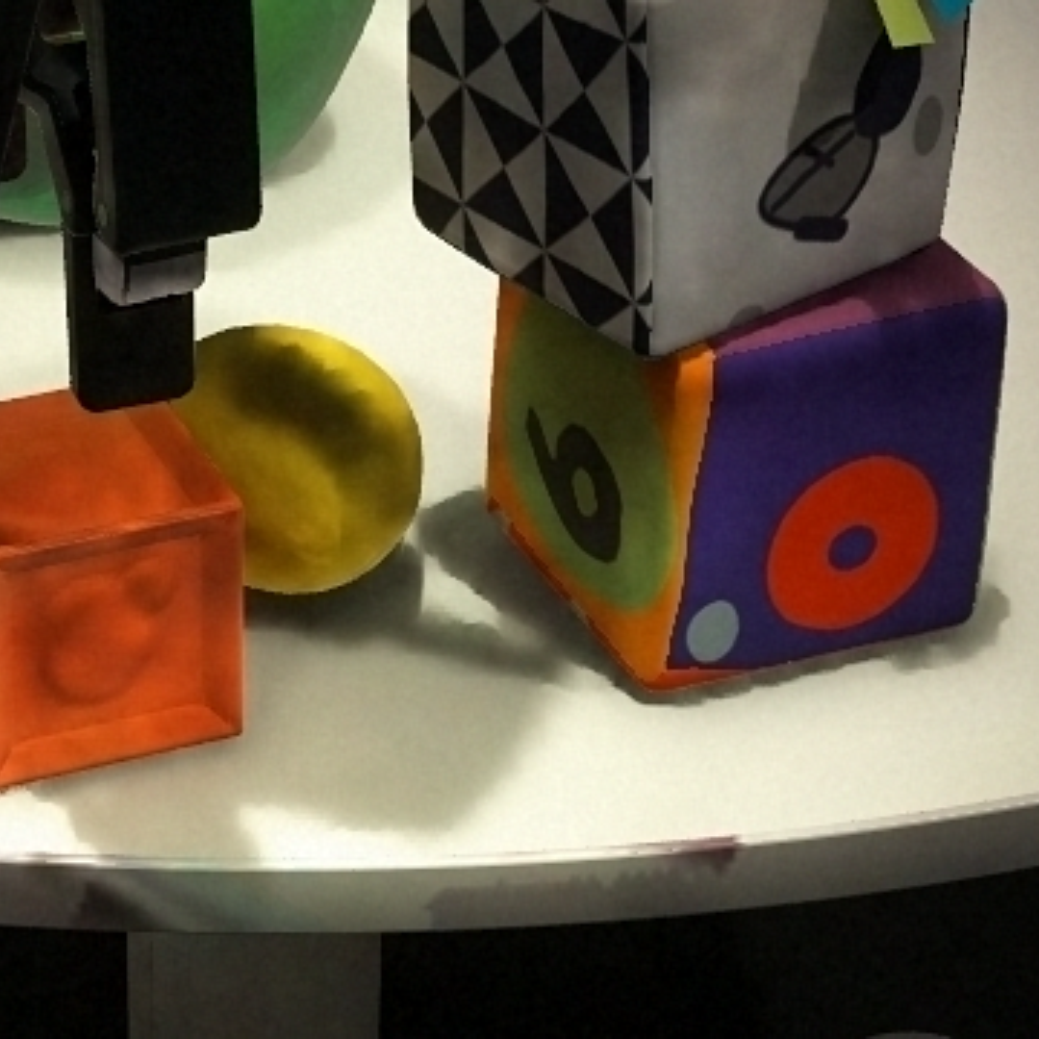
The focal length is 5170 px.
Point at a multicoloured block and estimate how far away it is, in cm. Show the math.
Pixel: (743, 477)
Opposite edges: (484, 494), (995, 447)
Size in pixels = √((995 - 484)² + (494 - 447)²) = 513 px
Real size ≈ 10.7 cm
Distance = focal length × real size / size in pixels = 5170 × 10.7 / 513 = 107.8 cm
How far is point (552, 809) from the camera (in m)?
0.98
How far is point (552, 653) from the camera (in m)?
1.03
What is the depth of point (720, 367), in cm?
97.3
